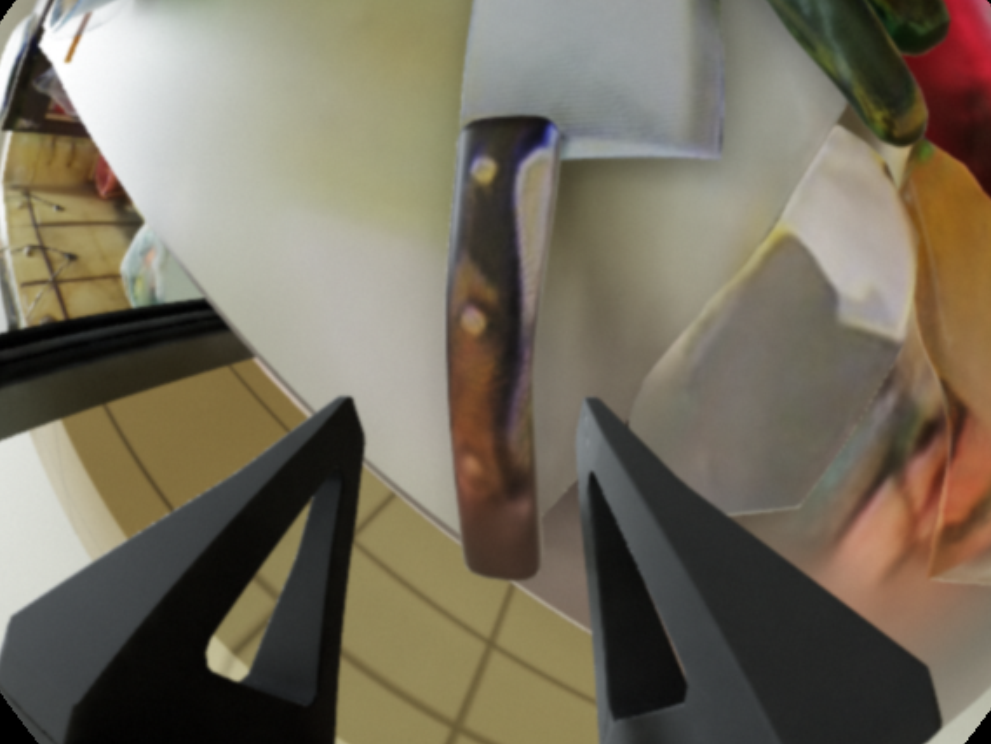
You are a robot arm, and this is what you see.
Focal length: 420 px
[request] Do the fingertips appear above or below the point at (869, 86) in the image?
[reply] below
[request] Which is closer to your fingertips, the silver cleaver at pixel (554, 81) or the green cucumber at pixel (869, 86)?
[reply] silver cleaver
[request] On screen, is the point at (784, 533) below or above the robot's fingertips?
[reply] below
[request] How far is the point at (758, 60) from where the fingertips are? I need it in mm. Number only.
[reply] 145
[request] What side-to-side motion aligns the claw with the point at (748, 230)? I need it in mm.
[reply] 84 to the right
